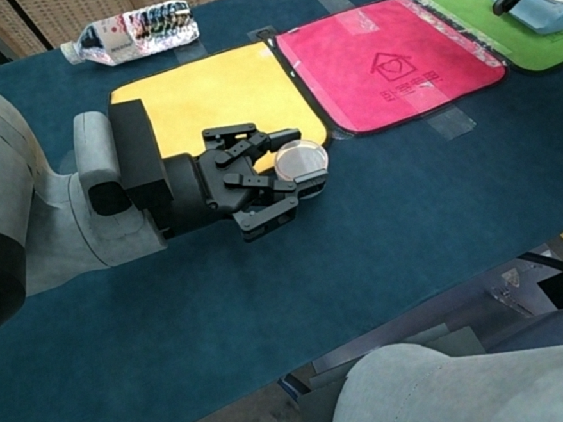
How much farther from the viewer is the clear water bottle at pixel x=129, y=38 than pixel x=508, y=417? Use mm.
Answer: 434
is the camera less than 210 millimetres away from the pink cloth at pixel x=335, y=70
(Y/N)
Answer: N
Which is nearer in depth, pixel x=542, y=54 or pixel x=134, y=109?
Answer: pixel x=134, y=109
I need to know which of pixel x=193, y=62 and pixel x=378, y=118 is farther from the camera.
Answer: pixel x=193, y=62
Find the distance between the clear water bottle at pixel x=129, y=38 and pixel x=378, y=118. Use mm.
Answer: 439
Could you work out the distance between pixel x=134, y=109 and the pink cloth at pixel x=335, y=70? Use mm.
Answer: 346
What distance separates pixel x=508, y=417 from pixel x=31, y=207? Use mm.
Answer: 277
